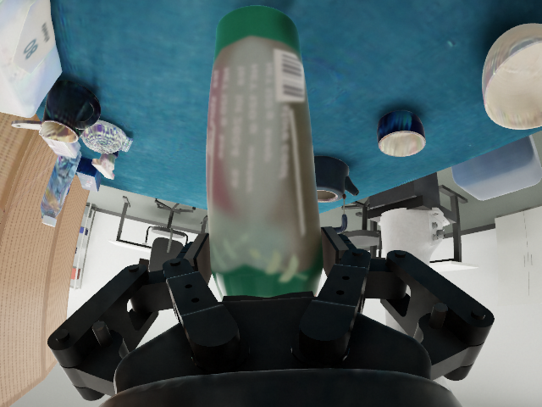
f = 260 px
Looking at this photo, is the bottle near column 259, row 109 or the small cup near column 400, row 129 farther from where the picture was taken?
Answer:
the small cup
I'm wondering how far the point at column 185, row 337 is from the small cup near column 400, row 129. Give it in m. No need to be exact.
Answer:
approximately 0.29 m
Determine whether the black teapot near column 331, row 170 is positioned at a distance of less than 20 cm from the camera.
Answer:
nope
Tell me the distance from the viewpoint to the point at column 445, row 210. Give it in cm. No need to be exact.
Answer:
approximately 58 cm
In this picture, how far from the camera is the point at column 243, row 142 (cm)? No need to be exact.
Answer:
approximately 12 cm
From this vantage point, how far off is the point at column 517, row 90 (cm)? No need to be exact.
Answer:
approximately 17 cm
